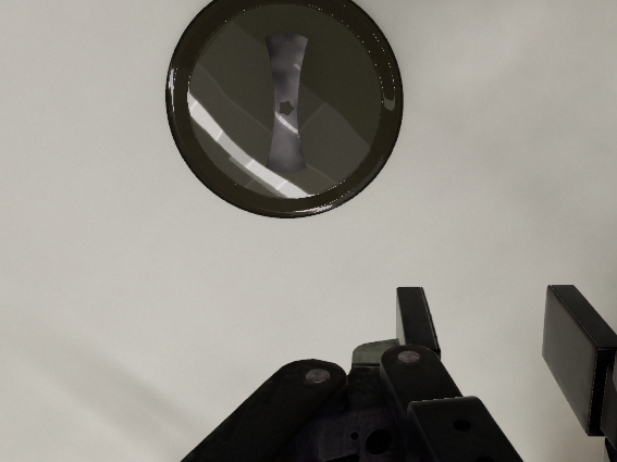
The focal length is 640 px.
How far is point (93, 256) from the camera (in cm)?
31.4
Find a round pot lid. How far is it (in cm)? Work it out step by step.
Location: (251, 107)
Edges: (165, 105), (403, 105)
Size in pixels = 403 - 165 = 238 px
Real size ~ 11.1 cm
Distance from the camera = focal length * real size / size in pixels = 640 * 11.1 / 238 = 29.8 cm
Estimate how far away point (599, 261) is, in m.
0.341
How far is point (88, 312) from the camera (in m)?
0.321
